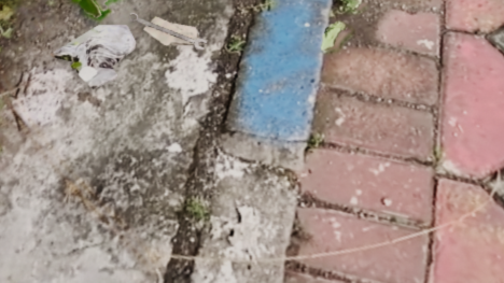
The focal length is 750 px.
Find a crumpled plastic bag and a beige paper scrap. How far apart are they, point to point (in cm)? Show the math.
Crumpled plastic bag: pixel (102, 43), depth: about 126.5 cm
Beige paper scrap: pixel (190, 31), depth: about 132.5 cm
Offset across the image: about 14.3 cm
Depth offset = 132.5 - 126.5 = 6.0 cm
Total distance = sqrt(offset across the image^2 + depth offset^2) = sqrt(14.3^2 + 6.0^2) = 15.5 cm
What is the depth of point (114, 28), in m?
1.300
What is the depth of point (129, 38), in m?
1.293
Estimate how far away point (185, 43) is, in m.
1.310
